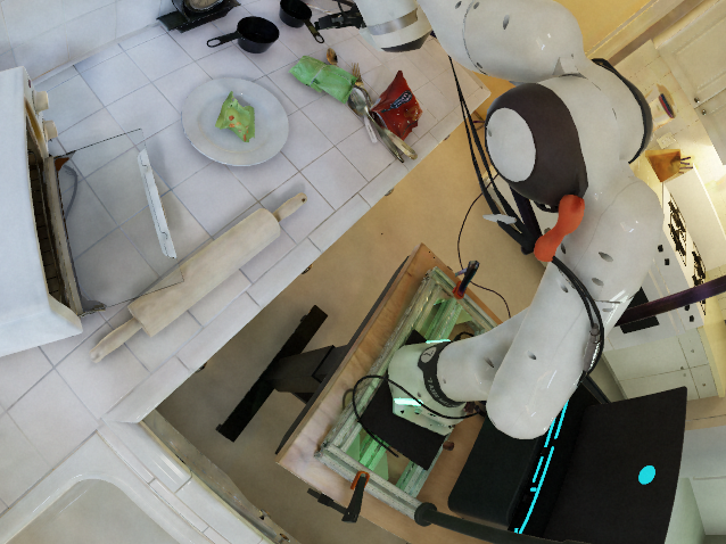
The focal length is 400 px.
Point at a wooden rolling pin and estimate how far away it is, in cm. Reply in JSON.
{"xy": [209, 266], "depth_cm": 58.1}
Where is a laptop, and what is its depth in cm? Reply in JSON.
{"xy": [616, 435], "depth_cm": 53.9}
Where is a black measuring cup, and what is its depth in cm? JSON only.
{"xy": [288, 9], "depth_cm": 91.8}
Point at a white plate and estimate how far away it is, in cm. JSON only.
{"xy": [217, 141], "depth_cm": 70.9}
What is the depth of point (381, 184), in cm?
83.0
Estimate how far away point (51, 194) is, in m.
0.538
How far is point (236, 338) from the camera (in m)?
1.512
